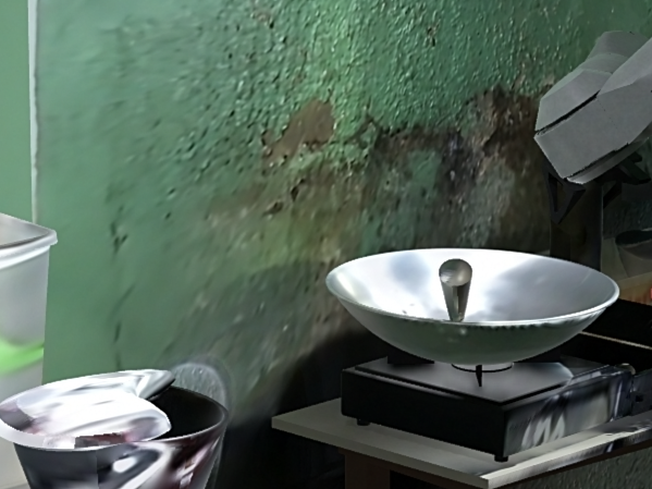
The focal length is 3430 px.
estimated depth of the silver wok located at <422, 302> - 4.05 m
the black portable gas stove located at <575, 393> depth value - 3.88 m
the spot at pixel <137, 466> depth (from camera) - 3.48 m
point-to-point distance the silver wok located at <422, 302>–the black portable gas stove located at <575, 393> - 0.26 m
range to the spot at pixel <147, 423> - 3.49 m
